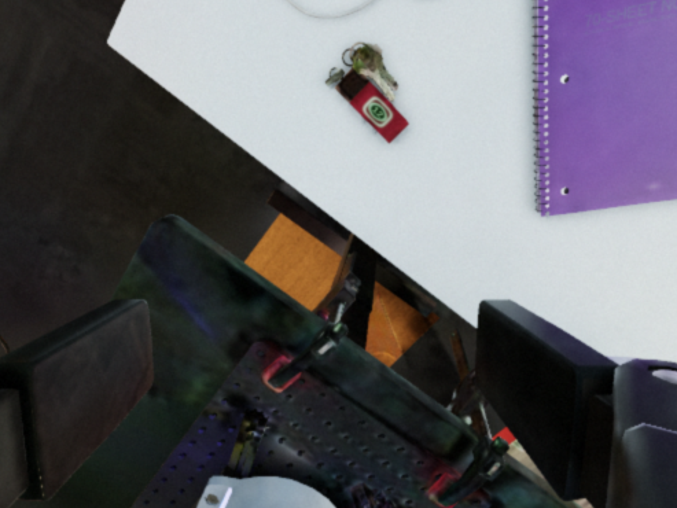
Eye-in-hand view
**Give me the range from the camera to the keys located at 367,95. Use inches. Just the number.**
15.8

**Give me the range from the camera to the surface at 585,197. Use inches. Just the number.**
15.8

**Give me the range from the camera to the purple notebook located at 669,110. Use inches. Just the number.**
14.5

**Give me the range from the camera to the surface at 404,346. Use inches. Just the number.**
51.7

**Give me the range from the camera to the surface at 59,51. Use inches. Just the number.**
45.2

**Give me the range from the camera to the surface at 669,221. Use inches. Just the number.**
16.2

